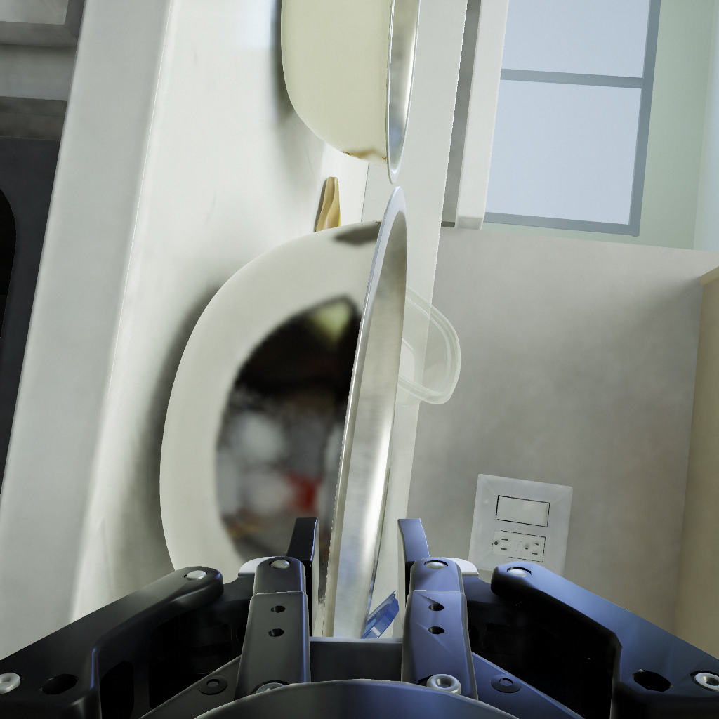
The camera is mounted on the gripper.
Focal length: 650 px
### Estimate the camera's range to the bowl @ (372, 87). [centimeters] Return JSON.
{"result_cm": 39.1}

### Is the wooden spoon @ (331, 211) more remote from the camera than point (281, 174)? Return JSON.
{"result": true}

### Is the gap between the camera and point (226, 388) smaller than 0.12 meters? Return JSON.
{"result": false}

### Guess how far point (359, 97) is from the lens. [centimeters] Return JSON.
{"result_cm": 40.0}

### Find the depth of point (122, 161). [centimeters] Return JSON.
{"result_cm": 26.1}

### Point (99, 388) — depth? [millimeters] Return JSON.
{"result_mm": 253}

